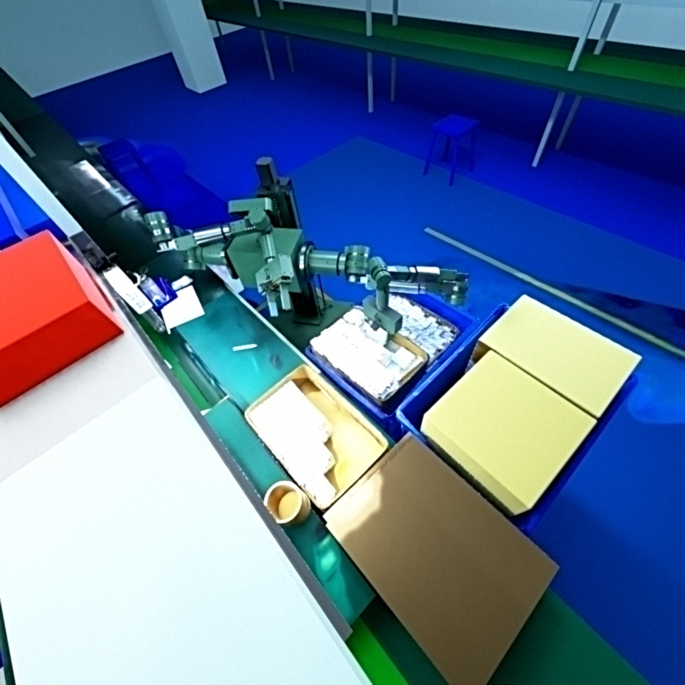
shallower of the pale yellow box at (578, 378) and pixel (237, 277) = the pale yellow box at (578, 378)
camera distance pixel (313, 348) minus pixel (9, 376) = 58.3 centimeters
pixel (358, 389) depth beyond pixel (81, 441) = 52.4 centimeters
further back: pixel (13, 285) or pixel (437, 384) = pixel (437, 384)
